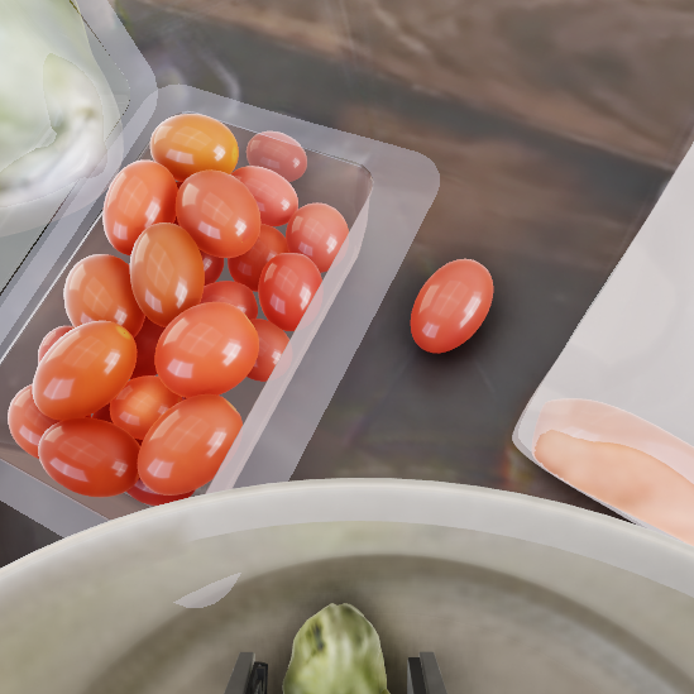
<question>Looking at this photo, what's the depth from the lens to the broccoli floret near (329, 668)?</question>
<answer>Looks like 164 mm.</answer>
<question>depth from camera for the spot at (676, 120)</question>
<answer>Maybe 242 mm.</answer>
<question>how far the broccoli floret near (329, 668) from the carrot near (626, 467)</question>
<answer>roughly 92 mm</answer>
